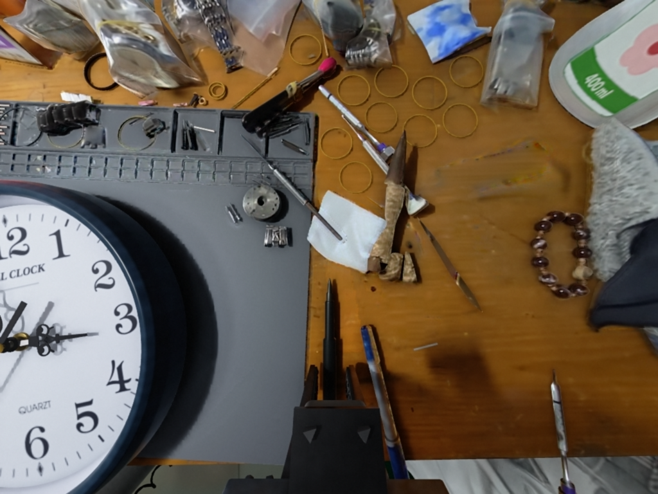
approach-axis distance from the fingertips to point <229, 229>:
1.1 centimeters
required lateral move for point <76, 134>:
left
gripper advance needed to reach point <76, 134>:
1.4 centimeters
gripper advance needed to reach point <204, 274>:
1.1 centimeters
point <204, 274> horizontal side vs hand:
left
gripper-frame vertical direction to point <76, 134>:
up
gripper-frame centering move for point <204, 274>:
left: 11.5 centimeters, then up: 8.6 centimeters
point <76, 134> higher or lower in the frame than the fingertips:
higher
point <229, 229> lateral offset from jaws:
left: 9.4 centimeters
